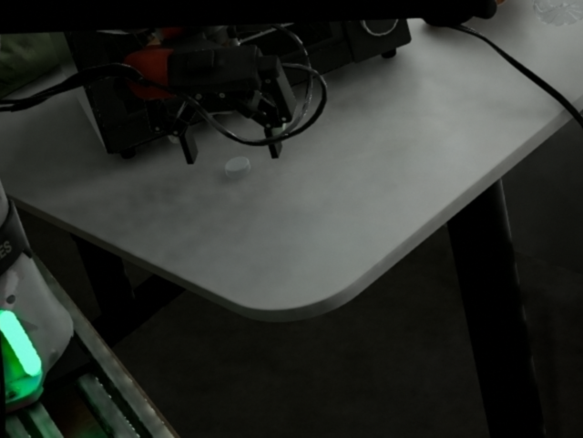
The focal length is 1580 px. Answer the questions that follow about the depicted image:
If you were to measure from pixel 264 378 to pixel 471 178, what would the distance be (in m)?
1.060

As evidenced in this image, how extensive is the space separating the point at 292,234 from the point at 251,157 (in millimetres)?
158

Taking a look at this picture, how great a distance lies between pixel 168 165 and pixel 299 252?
243mm

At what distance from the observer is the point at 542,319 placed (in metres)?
2.497

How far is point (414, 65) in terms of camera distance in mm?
1737

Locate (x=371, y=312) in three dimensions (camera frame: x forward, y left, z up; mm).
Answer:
(2607, -132, -154)

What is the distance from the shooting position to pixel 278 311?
143.6 centimetres

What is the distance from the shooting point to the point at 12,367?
1.338 m

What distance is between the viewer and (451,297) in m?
2.592

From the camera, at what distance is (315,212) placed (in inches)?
60.97

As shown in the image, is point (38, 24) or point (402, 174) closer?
point (38, 24)

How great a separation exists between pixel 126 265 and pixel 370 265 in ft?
4.813

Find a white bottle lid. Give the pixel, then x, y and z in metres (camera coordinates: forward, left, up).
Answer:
(233,172), at (1.626, 0.060, 0.048)

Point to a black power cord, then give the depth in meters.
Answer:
[527,72], 1.615 meters

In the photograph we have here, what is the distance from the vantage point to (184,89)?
1.460 metres

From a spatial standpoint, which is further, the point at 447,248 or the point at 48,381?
the point at 447,248

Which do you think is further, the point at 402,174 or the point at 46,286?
the point at 402,174

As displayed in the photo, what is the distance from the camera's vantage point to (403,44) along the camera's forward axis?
5.696 ft

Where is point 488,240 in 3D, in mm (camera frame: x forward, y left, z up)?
(1795, -224, -24)
